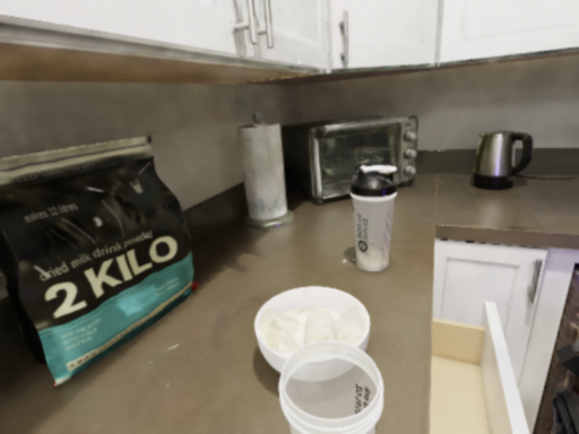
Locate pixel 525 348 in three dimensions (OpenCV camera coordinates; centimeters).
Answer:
(68.8, 38.5, 93.2)

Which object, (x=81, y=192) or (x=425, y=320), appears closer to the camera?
(x=81, y=192)

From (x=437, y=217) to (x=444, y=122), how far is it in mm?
627

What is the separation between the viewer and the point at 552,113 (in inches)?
48.13

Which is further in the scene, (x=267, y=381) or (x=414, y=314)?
(x=414, y=314)

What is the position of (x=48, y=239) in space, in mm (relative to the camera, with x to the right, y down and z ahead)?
(-341, 31, 451)

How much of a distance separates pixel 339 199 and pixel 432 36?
60.2 centimetres

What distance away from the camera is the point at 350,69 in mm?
974

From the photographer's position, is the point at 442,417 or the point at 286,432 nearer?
the point at 286,432

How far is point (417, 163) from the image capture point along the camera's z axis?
4.783ft

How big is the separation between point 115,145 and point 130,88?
23.9 centimetres

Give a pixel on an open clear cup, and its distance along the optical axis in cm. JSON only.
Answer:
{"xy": [340, 389], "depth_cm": 34.2}

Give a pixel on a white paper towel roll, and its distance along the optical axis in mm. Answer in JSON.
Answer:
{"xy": [273, 194], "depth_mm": 974}

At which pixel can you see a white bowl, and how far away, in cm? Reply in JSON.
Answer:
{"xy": [319, 294], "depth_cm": 53.3}

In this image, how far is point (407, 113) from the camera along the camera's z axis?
4.664 ft

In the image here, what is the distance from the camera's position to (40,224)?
448 mm

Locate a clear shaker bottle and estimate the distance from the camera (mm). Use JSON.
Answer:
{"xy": [374, 211], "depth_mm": 641}

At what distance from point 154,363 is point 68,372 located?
4.69 inches

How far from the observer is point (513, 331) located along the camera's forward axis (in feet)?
3.046

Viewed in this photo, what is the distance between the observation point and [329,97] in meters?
1.532

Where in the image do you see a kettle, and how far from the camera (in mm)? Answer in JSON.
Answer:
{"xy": [498, 142], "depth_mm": 1114}

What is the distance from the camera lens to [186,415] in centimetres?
40.9
